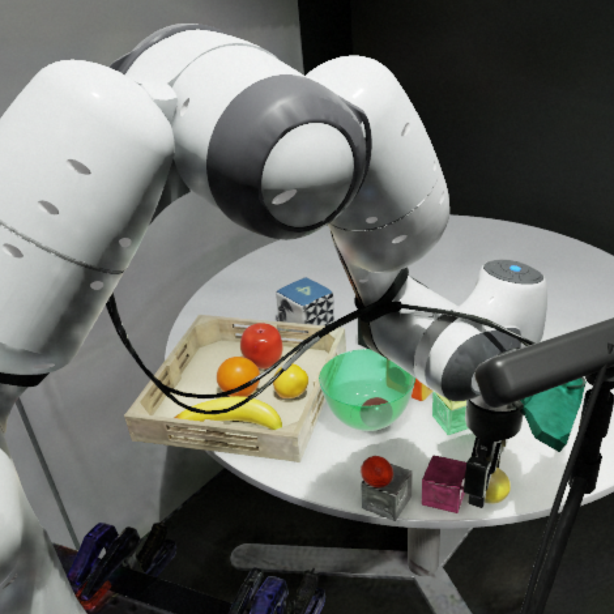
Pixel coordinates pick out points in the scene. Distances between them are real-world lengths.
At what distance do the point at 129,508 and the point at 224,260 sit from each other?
677 mm

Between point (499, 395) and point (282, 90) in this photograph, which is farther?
point (282, 90)

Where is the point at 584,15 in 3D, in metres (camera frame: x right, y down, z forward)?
(0.594, -0.621, 1.603)

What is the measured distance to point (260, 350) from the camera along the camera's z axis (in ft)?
4.244

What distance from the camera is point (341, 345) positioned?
1.326 metres

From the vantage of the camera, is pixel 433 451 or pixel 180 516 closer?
pixel 433 451

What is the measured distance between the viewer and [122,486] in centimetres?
186.4

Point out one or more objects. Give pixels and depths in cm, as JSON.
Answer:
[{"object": "pink cube", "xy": [439, 476], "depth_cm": 100.4}]

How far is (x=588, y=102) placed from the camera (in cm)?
167.4

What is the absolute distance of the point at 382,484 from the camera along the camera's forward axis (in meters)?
0.972

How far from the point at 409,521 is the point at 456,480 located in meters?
0.090

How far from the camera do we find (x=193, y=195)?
5.879ft

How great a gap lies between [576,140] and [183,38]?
1.394 meters

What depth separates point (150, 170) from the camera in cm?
48.9

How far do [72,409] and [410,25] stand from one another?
1.232 meters

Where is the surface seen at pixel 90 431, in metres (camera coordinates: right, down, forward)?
(-0.493, 0.290, 1.739)

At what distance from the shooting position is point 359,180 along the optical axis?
516mm
